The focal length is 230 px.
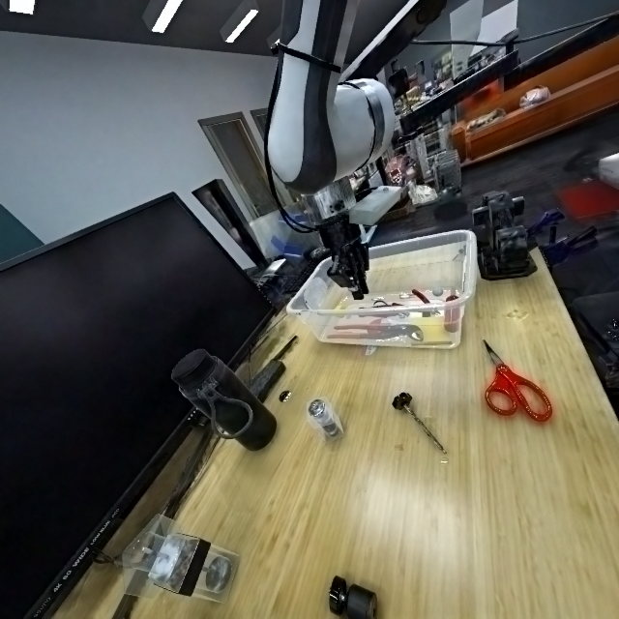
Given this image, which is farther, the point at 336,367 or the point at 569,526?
the point at 336,367

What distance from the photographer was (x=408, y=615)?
246mm

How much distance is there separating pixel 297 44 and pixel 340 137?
0.081m

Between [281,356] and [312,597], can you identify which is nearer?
[312,597]

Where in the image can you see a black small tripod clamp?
(358, 603)

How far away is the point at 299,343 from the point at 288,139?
528 millimetres

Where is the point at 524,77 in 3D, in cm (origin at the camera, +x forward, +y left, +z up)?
(45.2, -41.6, 44.7)

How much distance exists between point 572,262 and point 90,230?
232.1cm

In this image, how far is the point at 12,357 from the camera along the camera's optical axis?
0.368 metres

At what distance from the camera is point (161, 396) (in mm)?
492

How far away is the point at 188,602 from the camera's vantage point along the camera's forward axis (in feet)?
1.093

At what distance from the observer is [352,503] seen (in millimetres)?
340

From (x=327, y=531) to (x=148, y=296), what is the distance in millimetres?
545

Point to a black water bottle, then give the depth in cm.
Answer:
(215,390), 36.9 cm

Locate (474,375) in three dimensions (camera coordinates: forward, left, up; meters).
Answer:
(0.406, -0.287, -0.115)

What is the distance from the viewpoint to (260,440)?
1.503ft

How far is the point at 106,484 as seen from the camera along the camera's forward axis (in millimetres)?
408

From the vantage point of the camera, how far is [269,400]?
0.567m

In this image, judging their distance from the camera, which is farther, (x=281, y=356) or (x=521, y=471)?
(x=281, y=356)
